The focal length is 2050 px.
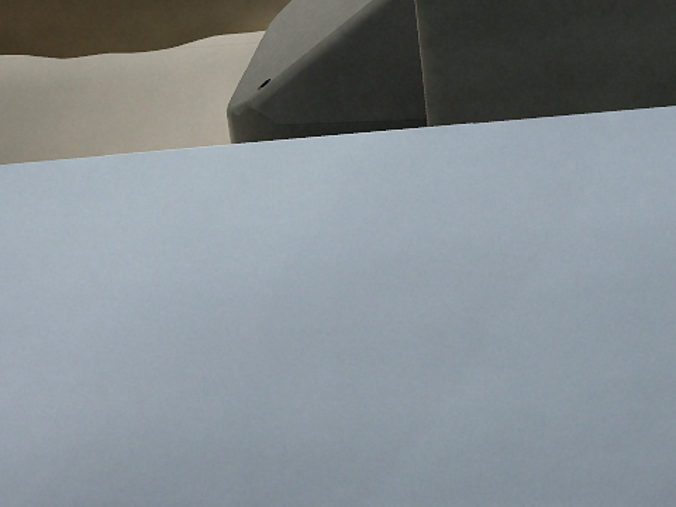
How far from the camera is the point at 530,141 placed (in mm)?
627

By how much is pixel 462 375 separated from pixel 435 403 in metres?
0.014

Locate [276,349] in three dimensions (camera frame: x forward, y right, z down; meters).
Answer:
(0.531, -0.016, 0.025)

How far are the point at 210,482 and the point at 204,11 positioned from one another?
1.172m

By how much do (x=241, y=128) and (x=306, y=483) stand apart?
83.2 centimetres

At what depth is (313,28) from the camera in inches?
51.96

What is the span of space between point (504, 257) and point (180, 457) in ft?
0.392

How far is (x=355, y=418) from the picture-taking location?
1.630 ft

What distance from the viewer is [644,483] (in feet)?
1.505

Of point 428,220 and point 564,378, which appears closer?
point 564,378

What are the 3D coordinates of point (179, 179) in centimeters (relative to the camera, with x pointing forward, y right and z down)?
(63.2, -4.9, -2.3)

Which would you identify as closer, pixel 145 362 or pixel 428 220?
pixel 145 362

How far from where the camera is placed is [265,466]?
1.584 feet

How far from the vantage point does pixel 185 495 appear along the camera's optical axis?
0.476m

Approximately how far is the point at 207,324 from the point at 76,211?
9.0 cm

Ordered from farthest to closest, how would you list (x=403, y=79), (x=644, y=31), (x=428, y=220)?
(x=403, y=79) > (x=644, y=31) > (x=428, y=220)

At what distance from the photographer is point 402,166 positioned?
621mm

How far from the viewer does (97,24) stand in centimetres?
159.5

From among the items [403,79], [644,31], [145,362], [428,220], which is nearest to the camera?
[145,362]

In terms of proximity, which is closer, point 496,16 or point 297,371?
point 297,371

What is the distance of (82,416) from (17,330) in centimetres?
5.4

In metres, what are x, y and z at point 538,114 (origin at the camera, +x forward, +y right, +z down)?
(1.066, 0.104, -0.072)

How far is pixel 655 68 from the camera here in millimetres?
1044
